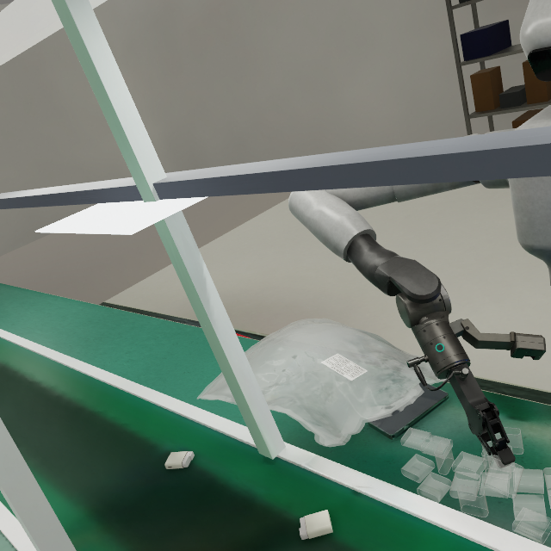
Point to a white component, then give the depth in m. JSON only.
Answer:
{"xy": [315, 529], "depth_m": 0.913}

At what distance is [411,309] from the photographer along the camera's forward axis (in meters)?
0.869

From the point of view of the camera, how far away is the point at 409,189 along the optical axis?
40.26 inches

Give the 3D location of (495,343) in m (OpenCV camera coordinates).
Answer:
(0.333, 0.102, 0.840)

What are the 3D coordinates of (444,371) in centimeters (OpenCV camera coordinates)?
(25.2, 14.3, 82.9)

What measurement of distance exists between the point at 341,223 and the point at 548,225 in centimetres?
33.6

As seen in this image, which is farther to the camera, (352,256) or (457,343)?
(352,256)

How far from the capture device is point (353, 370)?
1170 mm

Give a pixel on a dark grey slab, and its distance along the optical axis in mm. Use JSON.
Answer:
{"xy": [413, 415], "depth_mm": 1101}

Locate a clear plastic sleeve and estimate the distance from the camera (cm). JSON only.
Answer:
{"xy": [414, 439], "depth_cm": 103.2}

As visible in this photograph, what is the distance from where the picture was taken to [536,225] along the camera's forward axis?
89.0 centimetres

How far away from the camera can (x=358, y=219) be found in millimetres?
1000

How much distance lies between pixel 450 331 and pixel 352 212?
28.7 centimetres

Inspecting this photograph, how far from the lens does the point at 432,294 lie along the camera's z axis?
2.777 feet

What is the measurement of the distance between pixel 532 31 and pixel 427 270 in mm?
362

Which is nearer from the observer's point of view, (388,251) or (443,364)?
(443,364)

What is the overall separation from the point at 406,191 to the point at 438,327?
29.3cm

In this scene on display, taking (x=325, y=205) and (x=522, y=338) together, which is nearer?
(x=522, y=338)

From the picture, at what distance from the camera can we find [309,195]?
106.3 centimetres

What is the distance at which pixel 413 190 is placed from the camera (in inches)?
40.28
